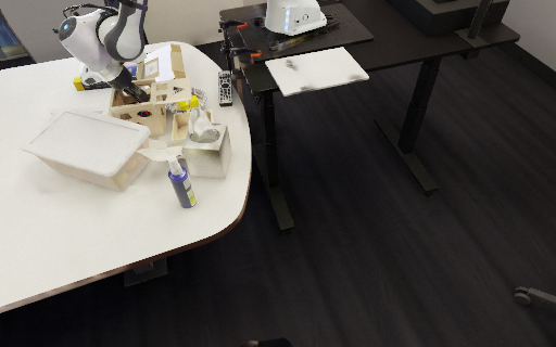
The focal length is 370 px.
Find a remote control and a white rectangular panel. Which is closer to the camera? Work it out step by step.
Remote control: at (225, 92), depth: about 138.7 cm
White rectangular panel: at (312, 74), depth: about 121.9 cm
Depths: 121.9 < 138.7
Closer to the camera: white rectangular panel
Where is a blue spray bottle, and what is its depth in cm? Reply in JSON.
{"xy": [182, 189], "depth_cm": 100.4}
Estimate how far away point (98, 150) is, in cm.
108.0
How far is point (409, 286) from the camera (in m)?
1.672
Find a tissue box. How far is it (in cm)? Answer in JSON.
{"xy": [211, 159], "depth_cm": 107.8}
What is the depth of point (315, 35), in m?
1.359
